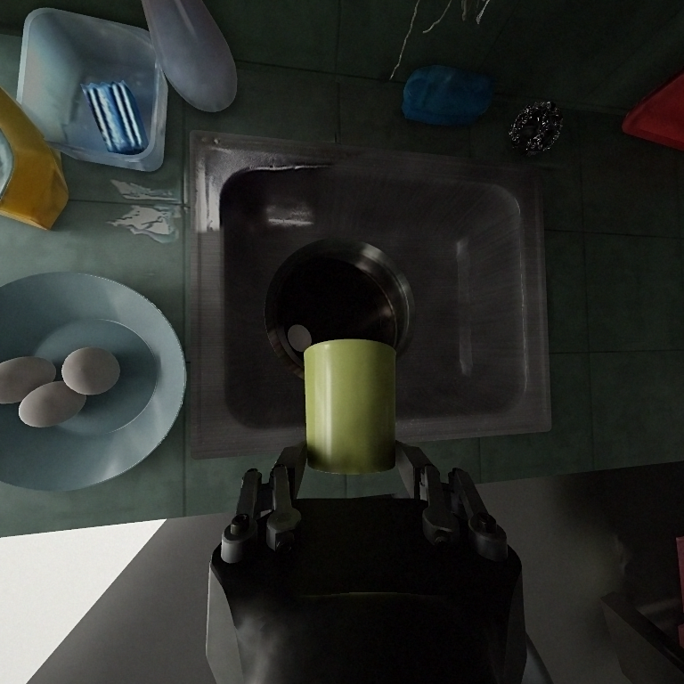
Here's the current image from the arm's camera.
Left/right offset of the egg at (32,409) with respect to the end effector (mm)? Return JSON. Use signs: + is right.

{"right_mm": -316}

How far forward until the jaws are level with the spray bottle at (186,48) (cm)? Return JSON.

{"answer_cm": 1.6}

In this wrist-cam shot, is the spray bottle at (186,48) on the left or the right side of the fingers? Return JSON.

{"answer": "left"}

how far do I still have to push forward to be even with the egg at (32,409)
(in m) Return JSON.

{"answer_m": 0.032}

